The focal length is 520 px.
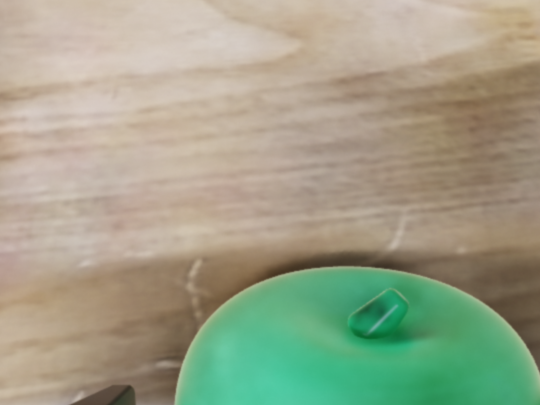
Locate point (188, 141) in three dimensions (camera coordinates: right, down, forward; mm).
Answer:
(-24, -18, 154)

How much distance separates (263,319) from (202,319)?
53mm

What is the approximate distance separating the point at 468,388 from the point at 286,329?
3.1 cm

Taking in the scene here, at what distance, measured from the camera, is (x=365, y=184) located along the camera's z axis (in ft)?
0.50

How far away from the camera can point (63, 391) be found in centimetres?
14.0

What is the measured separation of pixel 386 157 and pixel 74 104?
9.3 centimetres

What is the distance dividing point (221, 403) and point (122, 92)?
104mm

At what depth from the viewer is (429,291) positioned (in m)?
0.11

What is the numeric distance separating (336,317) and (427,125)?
0.258 ft

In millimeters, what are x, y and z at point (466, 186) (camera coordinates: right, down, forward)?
(59, -5, 154)

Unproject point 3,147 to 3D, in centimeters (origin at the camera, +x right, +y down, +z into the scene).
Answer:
(-7.5, -1.6, 15.2)

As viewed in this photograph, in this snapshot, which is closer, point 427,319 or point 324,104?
point 427,319

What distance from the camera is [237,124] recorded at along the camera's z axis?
0.16 m

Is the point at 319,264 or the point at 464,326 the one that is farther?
the point at 319,264

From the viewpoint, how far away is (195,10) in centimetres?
16.2

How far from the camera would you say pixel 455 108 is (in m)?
0.16

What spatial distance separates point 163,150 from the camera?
153 millimetres

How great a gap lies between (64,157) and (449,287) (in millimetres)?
110

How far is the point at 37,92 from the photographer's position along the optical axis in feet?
0.51

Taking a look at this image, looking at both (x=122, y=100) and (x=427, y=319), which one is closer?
(x=427, y=319)

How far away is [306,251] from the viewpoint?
149 millimetres
